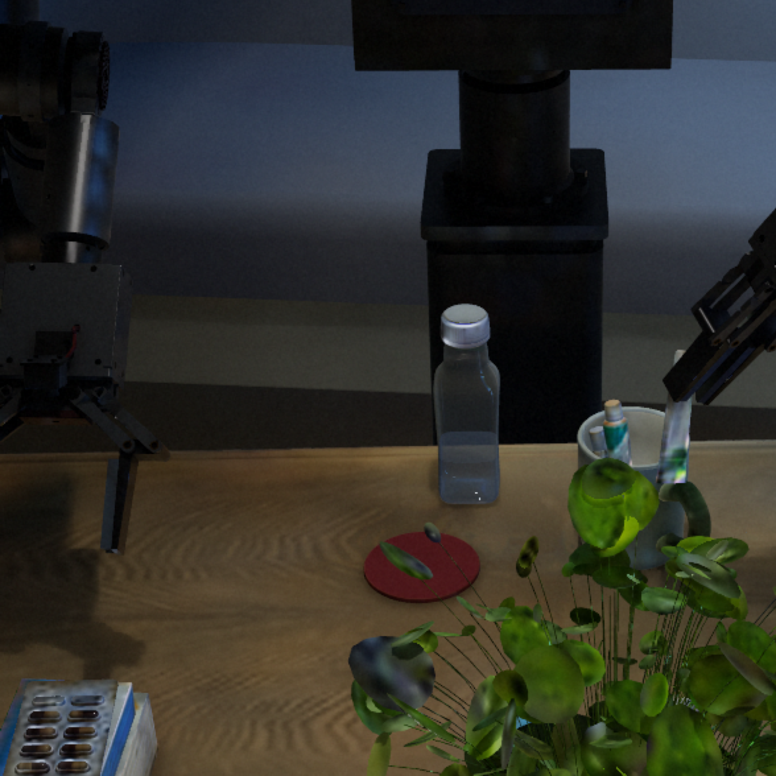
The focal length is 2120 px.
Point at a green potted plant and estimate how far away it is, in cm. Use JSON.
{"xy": [737, 679], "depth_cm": 110.2}
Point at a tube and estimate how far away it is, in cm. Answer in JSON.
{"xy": [675, 453], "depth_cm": 151.6}
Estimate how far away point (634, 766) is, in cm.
115.9
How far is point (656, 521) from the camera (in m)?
1.613
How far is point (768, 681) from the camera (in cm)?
105.8
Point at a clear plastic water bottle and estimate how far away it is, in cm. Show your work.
Position in the image: (457, 432)
Edge pixels: (435, 422), (498, 422)
Apparent size = 498 − 435 = 63 px
Actual size ≈ 5.0 cm
Distance from the camera = focal length × actual size ÷ apparent size = 2120 × 5.0 ÷ 63 = 168.3 cm
